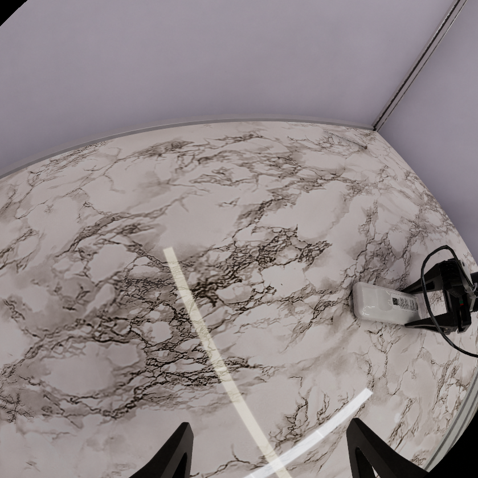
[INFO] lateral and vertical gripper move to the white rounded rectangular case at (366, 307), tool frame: 133 mm right; 38 mm down.
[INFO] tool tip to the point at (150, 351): 157 mm.
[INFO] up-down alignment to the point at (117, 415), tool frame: 82 mm down.
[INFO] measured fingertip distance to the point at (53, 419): 221 mm.
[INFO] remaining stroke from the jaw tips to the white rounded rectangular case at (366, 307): 184 mm.
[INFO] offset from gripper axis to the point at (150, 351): 110 mm left; 42 mm down.
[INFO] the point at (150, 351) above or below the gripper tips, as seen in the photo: Above.
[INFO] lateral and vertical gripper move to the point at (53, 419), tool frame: 205 mm left; 81 mm down.
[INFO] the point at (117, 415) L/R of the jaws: Left.
